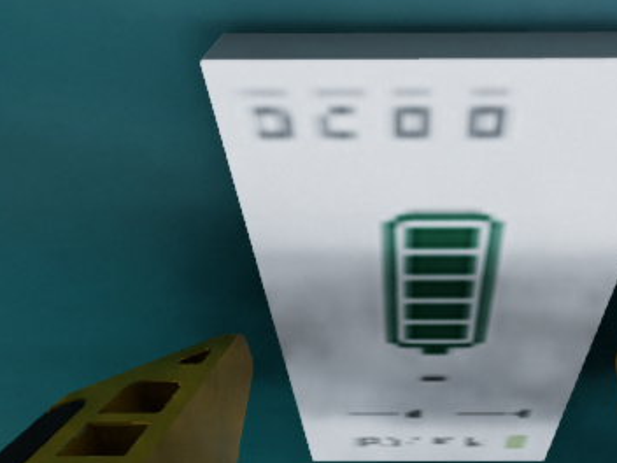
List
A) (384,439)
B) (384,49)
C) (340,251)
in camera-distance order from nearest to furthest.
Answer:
(384,49) < (340,251) < (384,439)

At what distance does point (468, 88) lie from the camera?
0.074 meters

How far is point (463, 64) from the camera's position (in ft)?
0.236

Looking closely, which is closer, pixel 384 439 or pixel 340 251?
pixel 340 251

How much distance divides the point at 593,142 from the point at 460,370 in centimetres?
6.9

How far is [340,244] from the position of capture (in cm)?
9.9

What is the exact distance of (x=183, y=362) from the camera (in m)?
0.112

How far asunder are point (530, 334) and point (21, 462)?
0.101 metres

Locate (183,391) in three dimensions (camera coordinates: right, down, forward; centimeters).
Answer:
(-2.3, 3.1, 9.9)

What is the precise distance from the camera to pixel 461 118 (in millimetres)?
77

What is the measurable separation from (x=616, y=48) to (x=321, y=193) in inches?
2.17

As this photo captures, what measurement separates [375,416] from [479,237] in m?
0.072

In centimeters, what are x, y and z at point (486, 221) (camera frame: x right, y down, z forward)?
(3.5, -0.2, 8.9)

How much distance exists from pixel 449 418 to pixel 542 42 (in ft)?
0.344

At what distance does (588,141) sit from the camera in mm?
75

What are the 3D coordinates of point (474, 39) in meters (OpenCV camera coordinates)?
(0.028, -0.032, 0.078)

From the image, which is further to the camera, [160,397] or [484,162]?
[160,397]

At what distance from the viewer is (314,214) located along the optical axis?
9.5 centimetres

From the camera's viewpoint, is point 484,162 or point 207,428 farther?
point 207,428

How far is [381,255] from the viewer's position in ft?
0.324

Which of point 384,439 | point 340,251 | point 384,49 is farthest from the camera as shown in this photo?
point 384,439

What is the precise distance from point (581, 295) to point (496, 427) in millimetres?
59

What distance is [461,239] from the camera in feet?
0.304
